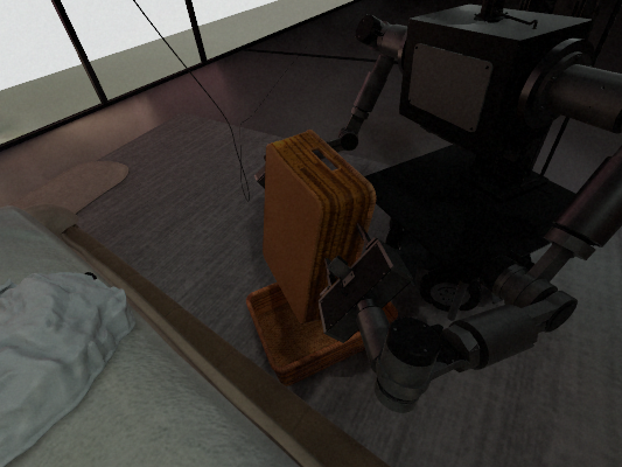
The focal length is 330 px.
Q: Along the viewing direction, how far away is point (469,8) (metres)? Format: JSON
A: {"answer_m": 0.775}
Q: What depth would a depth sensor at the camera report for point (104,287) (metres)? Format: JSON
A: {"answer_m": 0.659}
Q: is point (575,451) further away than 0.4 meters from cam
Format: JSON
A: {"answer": true}
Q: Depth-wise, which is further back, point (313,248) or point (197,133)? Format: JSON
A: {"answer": "point (197,133)"}
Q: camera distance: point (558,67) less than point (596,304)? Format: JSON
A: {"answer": true}
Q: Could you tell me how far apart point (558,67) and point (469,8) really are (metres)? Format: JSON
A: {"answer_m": 0.311}
